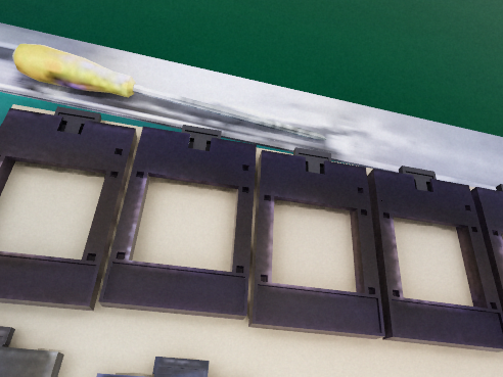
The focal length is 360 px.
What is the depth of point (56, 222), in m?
0.141
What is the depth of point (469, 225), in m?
0.170
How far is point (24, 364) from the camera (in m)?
0.111
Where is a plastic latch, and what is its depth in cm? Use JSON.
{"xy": [173, 366], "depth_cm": 12.1}
